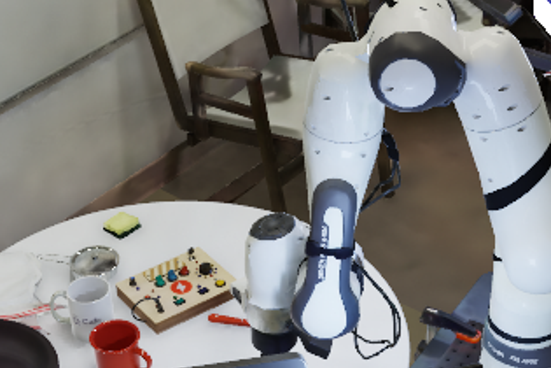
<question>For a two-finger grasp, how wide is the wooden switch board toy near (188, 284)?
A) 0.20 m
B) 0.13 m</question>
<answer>A</answer>
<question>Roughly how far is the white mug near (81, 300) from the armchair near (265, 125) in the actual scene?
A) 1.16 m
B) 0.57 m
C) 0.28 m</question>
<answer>A</answer>
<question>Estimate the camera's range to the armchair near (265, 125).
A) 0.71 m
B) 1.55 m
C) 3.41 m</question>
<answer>C</answer>
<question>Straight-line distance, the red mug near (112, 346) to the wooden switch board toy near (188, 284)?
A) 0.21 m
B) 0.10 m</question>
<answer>A</answer>
